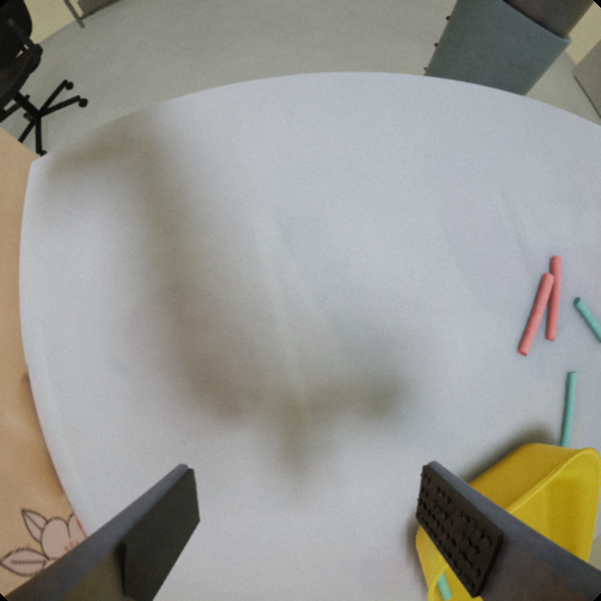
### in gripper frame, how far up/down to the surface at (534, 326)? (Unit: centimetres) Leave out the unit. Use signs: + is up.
6.4

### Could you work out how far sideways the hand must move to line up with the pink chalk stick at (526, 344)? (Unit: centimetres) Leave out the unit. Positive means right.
16.9

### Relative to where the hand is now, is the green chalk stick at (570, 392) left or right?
right

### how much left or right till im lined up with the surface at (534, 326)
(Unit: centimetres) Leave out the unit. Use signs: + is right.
17.9

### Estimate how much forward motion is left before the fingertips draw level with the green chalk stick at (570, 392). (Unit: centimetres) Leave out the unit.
8.2

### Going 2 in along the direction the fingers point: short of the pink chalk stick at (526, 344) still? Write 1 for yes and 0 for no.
1

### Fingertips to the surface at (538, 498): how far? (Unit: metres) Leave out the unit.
0.261

